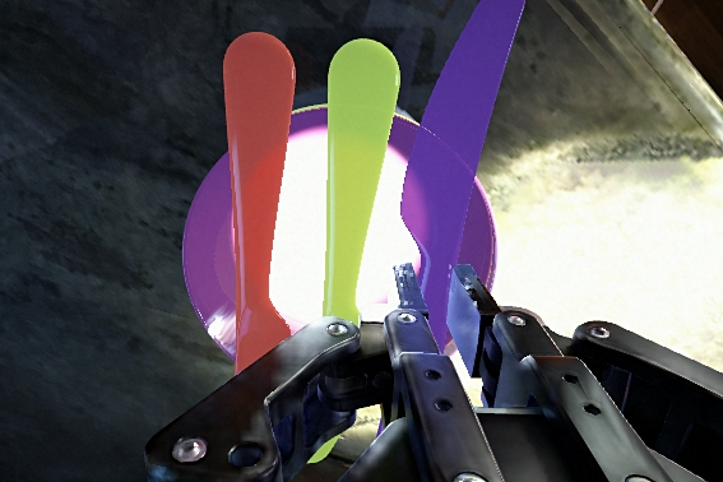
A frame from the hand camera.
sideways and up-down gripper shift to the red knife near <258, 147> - Left by 6 centimeters; up by 5 centimeters
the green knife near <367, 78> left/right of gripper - Left
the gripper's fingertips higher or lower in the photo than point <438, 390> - Higher
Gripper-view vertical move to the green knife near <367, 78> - Up
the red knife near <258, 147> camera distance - 16 centimeters
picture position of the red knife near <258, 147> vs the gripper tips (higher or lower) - Higher
